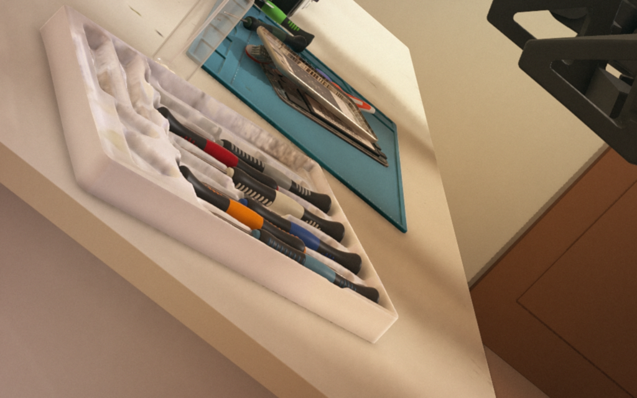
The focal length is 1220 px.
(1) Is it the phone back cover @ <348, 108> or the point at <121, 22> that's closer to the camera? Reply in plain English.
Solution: The point at <121, 22> is closer to the camera.
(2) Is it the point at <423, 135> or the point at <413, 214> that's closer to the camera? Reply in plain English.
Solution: The point at <413, 214> is closer to the camera.
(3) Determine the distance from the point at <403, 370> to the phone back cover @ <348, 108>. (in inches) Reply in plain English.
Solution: Estimated: 17.8 in.
